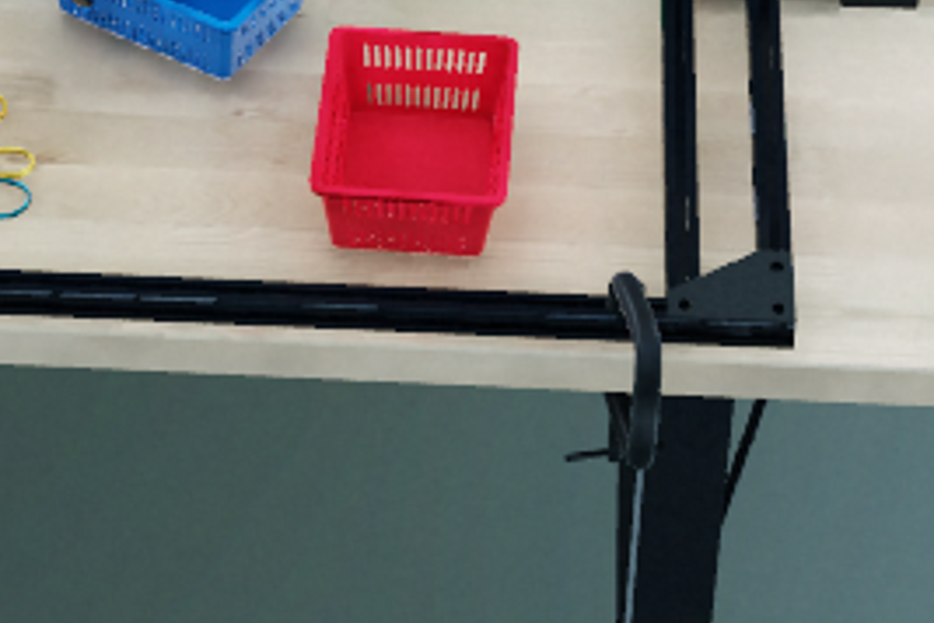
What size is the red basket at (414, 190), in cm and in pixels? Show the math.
Actual span ≈ 11.5 cm
Opposite edges: (315, 133), (510, 149)
Span in the image = √((510 - 315)² + (149 - 133)²) = 196 px
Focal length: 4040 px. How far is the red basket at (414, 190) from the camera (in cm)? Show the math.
Depth = focal length × actual span / span in the image = 4040 × 11.5 / 196 = 237.0 cm
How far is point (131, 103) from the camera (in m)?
2.499
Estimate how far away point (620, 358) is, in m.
2.338
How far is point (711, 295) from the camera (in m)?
2.342
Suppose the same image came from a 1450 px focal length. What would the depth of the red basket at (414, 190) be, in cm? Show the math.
Depth = focal length × actual span / span in the image = 1450 × 11.5 / 196 = 85.1 cm
